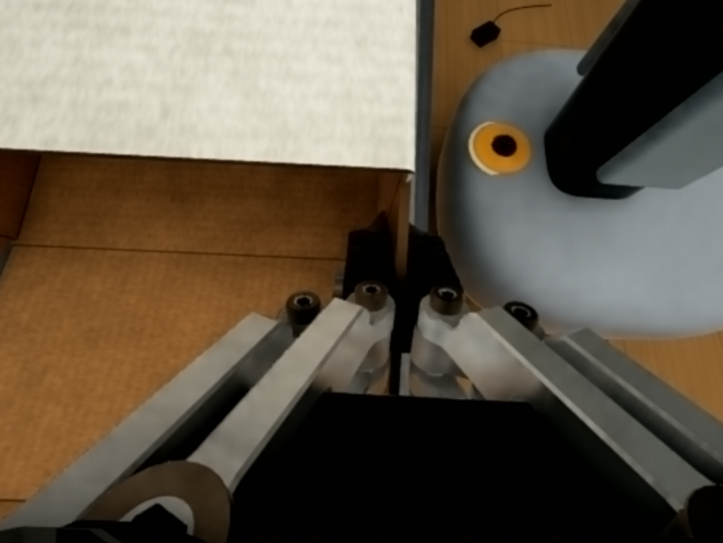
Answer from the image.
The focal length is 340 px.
dist pixel (400,31) to pixel (631,139)?
(A) 93.9 cm
(B) 45.9 cm
(C) 192.0 cm
(B)
I want to know how far pixel (379,83) is from the camera.
(A) 4.5 cm
(B) 7.3 cm
(B)
Measured from the camera, is pixel (277,128) farther than pixel (76,446)?
(A) No
(B) Yes
(A)
Depth of pixel (489,108) minus depth of pixel (400,31)?
(A) 49.9 cm
(B) 86.6 cm
(A)
Camera-to-pixel (597,245) range?
(A) 51.2 cm
(B) 25.3 cm
(A)
Looking at this photo, what's the depth of pixel (631,139)?
(A) 39.0 cm
(B) 18.8 cm
(A)
